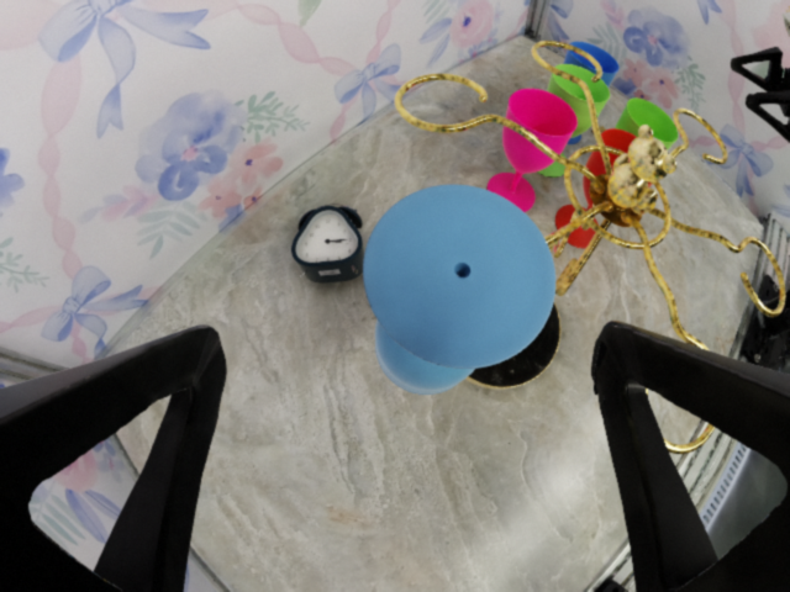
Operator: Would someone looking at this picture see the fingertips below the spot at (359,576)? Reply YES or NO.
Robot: NO.
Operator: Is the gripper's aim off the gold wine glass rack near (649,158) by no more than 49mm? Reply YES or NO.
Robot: NO.
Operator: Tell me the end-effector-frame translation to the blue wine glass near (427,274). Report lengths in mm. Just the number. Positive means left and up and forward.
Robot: (-8, -11, +60)
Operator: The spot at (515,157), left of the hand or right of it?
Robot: right
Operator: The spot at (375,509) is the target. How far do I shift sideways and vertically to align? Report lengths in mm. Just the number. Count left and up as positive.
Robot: (+26, -349)
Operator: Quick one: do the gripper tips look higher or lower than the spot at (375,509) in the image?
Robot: Higher.
